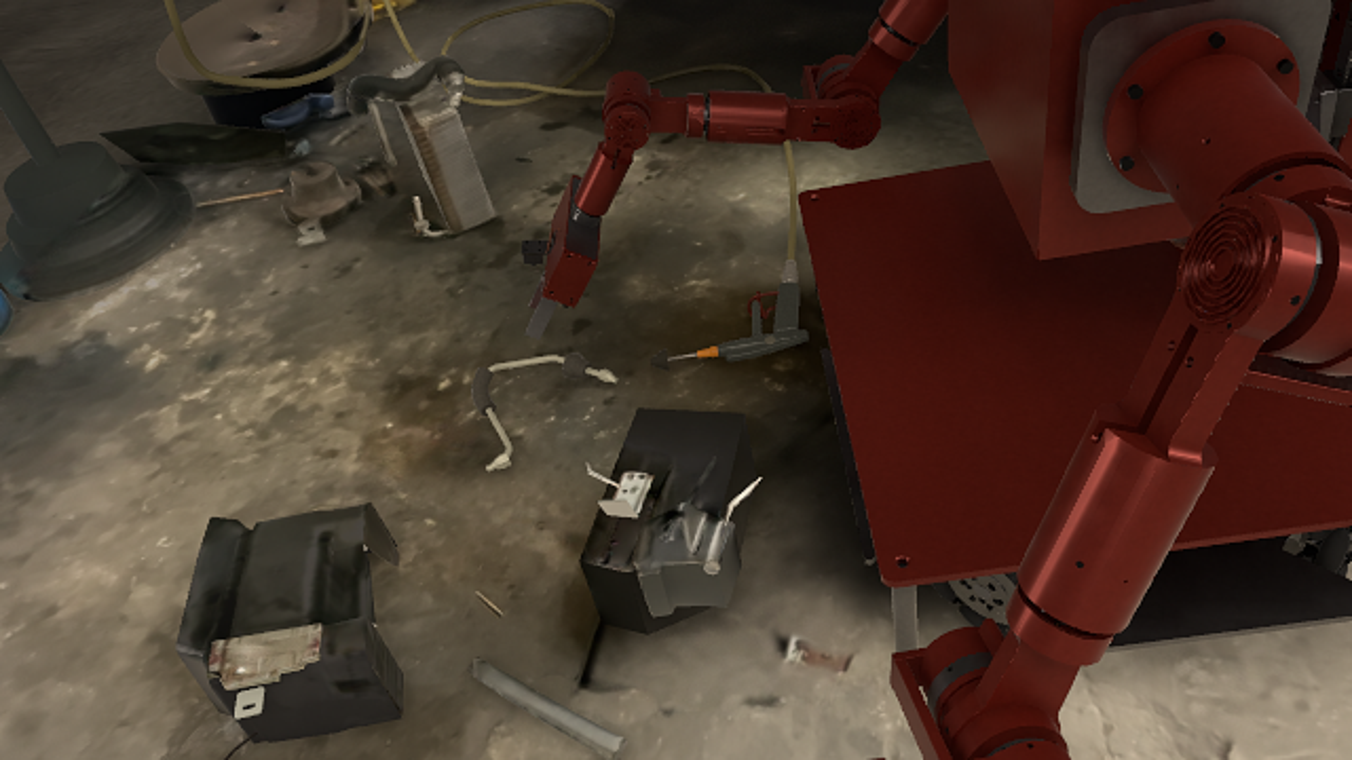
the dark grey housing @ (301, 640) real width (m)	0.22
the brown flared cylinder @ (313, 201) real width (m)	0.14
